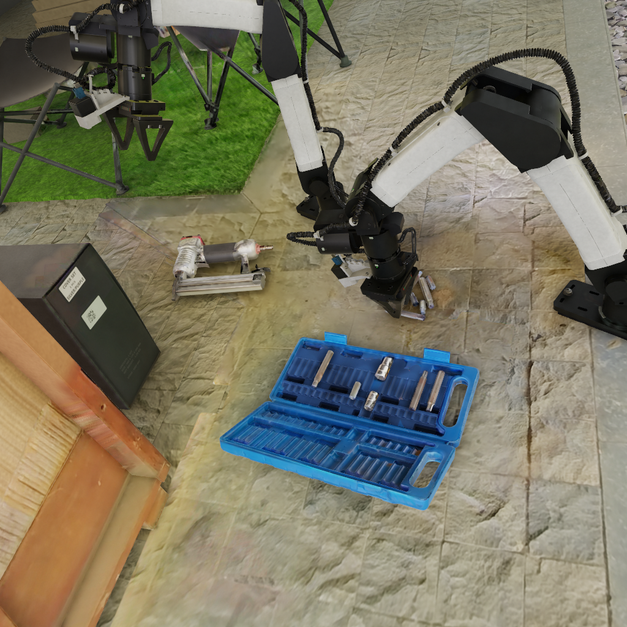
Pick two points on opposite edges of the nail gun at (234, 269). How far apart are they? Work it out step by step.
Real size ≈ 21.9 cm
Opposite edges: (173, 267), (271, 271)
Size in pixels = √((271 − 173)² + (271 − 267)²) = 98 px
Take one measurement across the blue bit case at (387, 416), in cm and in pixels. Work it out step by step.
Real size ≈ 32.0 cm
Opposite edges: (276, 383), (460, 439)
Size in pixels = √((460 − 276)² + (439 − 383)²) = 192 px
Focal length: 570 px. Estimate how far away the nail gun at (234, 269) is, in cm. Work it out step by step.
Depth = focal length × real size ÷ size in pixels = 570 × 21.9 ÷ 98 = 127.4 cm
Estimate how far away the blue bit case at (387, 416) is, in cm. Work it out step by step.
Depth = focal length × real size ÷ size in pixels = 570 × 32.0 ÷ 192 = 95.0 cm
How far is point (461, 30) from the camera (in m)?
1.738
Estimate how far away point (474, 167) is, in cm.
126.4
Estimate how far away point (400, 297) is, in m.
0.946
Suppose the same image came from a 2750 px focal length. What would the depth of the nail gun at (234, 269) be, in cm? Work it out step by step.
Depth = focal length × real size ÷ size in pixels = 2750 × 21.9 ÷ 98 = 614.5 cm
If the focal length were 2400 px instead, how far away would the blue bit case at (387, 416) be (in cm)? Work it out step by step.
Depth = focal length × real size ÷ size in pixels = 2400 × 32.0 ÷ 192 = 400.0 cm
